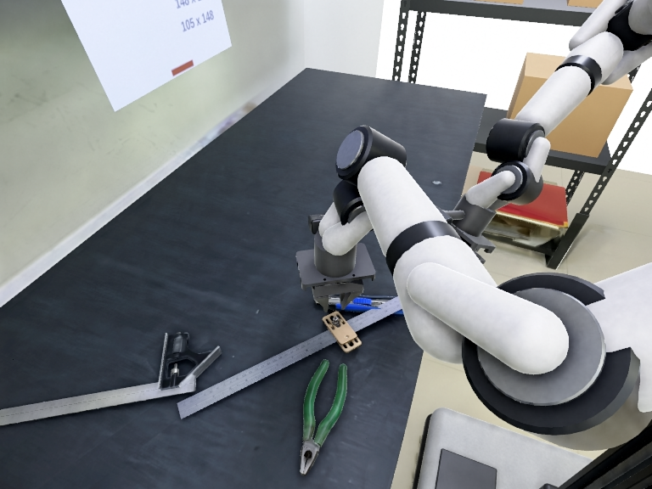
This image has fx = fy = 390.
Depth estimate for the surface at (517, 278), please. Approximately 23.7 centimetres
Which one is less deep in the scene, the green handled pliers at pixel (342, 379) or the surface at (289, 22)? The green handled pliers at pixel (342, 379)
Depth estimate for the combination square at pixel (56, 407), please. Approximately 56.1 centimetres
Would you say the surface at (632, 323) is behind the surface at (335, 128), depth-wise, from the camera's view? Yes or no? No
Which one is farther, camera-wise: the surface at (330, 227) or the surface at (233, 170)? The surface at (233, 170)
